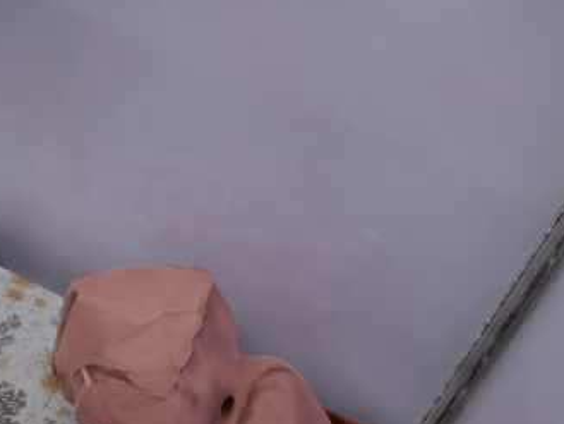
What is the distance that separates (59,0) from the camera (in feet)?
2.87

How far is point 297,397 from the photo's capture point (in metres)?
0.73

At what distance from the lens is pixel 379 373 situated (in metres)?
0.98

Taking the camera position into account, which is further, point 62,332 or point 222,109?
point 222,109

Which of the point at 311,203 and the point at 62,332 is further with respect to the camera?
the point at 311,203

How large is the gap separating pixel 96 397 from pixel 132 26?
0.49 metres

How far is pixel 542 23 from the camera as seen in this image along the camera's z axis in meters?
0.79

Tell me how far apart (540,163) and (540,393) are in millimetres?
267

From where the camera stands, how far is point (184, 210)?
951mm

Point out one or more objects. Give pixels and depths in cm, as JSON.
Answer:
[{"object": "pink cloth", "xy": [134, 352], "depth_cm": 62.2}]

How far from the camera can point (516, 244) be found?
0.88 metres

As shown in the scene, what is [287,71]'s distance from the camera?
0.85 metres

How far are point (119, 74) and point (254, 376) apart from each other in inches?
17.54

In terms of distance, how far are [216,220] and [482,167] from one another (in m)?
0.35

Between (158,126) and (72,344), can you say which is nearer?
(72,344)

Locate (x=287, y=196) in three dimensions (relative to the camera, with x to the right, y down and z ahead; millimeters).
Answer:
(6, -21, 915)

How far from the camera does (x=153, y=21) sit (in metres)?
0.86

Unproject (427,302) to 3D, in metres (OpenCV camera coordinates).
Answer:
(0.194, 0.122, 0.932)
